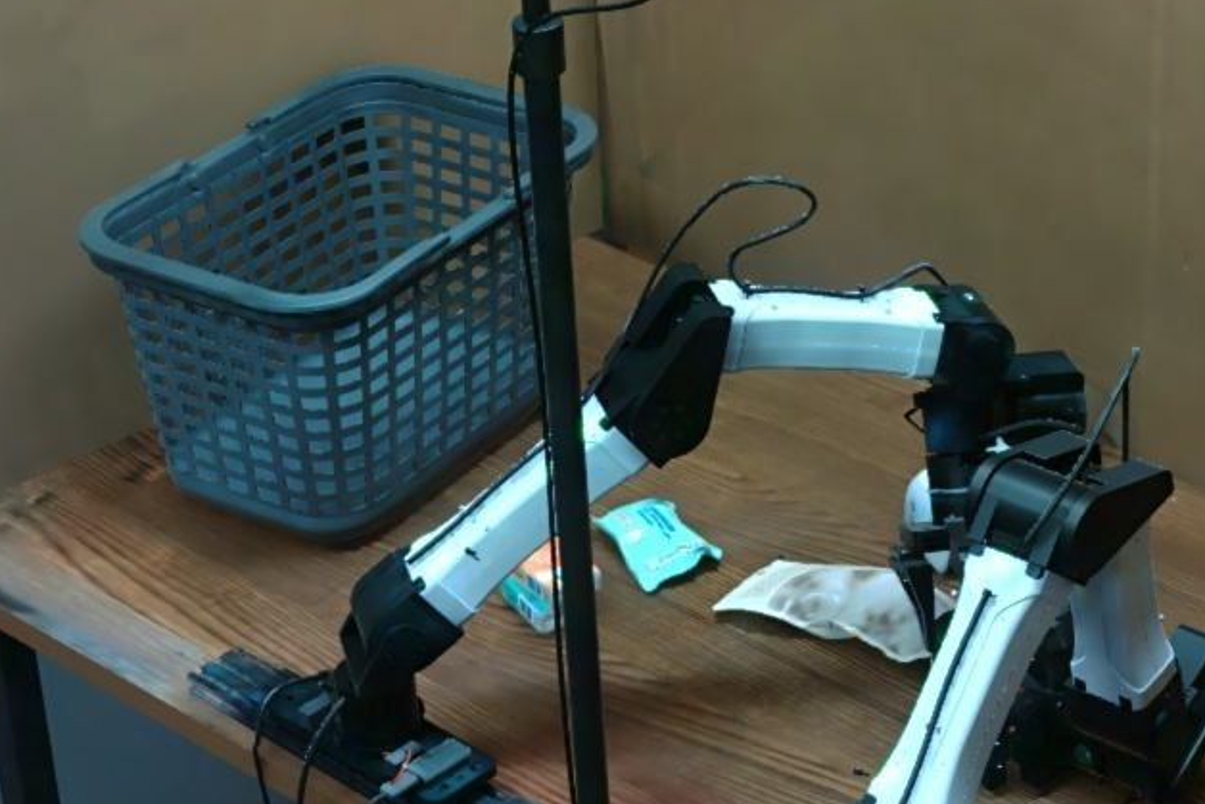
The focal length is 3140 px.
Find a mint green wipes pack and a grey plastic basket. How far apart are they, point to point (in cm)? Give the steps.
Mint green wipes pack: pixel (649, 557), depth ≈ 272.0 cm
Grey plastic basket: pixel (378, 373), depth ≈ 268.2 cm
Offset in the image plane ≈ 27.9 cm
Depth offset = 272.0 − 268.2 = 3.8 cm
Distance = √(offset in the image plane² + depth offset²) = √(27.9² + 3.8²) = 28.2 cm
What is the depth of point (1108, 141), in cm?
274.6
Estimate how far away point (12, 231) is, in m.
2.775
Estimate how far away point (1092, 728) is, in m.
2.330
